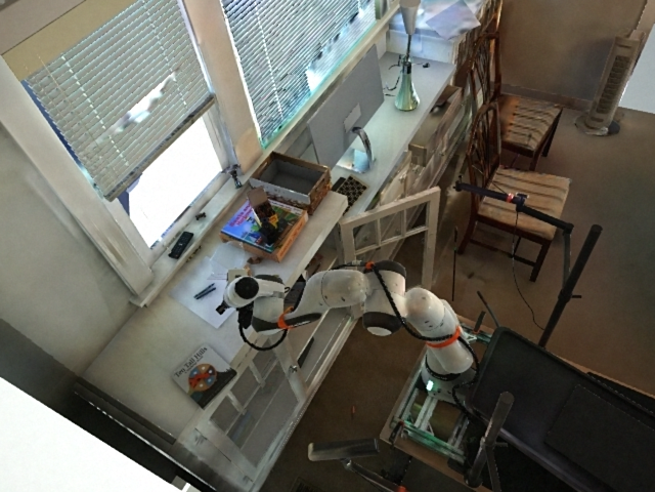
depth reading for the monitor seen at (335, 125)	8 feet
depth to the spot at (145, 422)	5 feet
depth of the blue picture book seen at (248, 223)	7 feet
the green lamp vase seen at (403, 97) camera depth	9 feet
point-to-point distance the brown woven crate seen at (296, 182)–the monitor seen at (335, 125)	1 foot
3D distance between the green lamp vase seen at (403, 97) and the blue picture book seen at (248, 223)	4 feet
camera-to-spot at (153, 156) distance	6 feet
